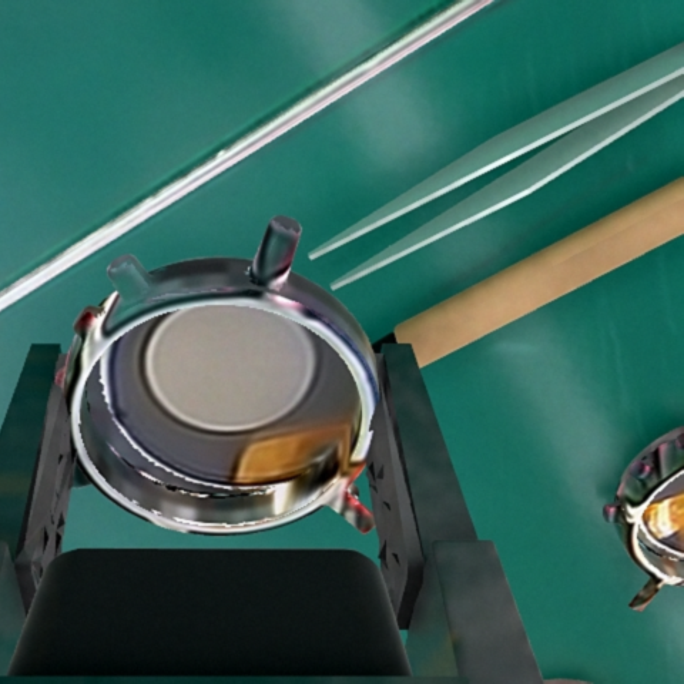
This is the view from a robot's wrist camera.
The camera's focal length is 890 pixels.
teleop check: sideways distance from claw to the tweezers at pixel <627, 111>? 0.070 m right
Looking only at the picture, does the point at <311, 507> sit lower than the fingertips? Yes
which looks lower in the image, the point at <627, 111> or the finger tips The finger tips
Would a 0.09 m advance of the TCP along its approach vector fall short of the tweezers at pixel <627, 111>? No
